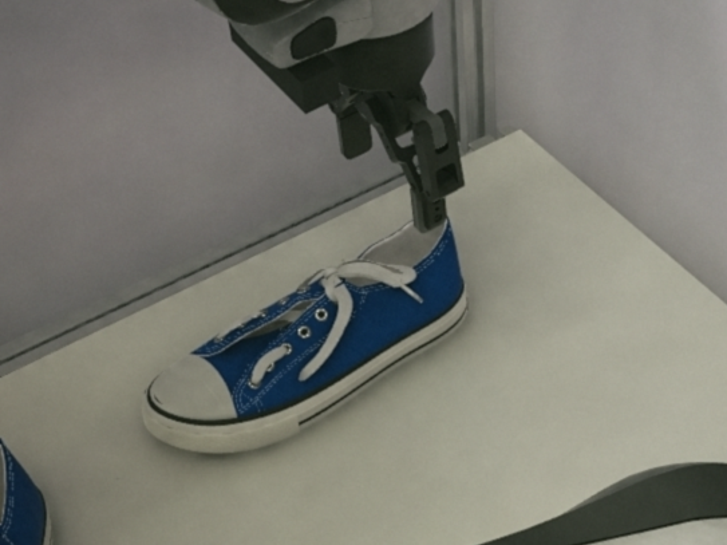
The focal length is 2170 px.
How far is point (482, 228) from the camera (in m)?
1.646
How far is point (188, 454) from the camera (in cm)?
148.1
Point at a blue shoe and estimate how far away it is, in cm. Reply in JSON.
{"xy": [363, 304], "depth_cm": 150.6}
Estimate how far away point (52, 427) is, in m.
1.501
